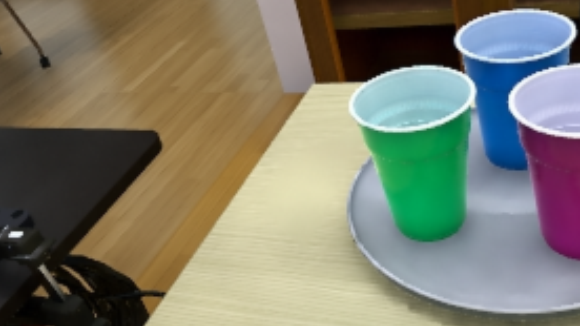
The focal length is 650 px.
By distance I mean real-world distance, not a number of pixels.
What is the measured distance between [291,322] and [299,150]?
23.5cm

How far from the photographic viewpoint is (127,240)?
1.857 m

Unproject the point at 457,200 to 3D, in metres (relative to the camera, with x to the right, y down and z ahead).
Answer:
(0.127, 0.029, 0.500)

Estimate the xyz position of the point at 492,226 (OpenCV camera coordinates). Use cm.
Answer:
(16.0, 4.9, 51.8)

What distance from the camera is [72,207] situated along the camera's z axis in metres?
0.589

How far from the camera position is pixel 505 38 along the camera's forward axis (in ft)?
1.866

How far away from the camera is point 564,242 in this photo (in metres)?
0.465

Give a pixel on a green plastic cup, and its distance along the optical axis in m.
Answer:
[431, 127], 0.440 m

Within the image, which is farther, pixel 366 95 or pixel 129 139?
pixel 129 139

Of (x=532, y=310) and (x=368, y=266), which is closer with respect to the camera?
(x=532, y=310)

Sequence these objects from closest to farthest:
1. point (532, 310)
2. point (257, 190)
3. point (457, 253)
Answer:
point (532, 310), point (457, 253), point (257, 190)

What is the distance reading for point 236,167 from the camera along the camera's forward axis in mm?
2035

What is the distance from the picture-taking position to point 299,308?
0.502 meters

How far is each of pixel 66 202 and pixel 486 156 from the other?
38.6 cm

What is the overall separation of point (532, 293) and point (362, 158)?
9.10 inches

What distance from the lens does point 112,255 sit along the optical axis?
71.55 inches

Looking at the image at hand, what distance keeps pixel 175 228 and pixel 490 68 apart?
1.451 m

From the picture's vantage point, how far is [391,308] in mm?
481
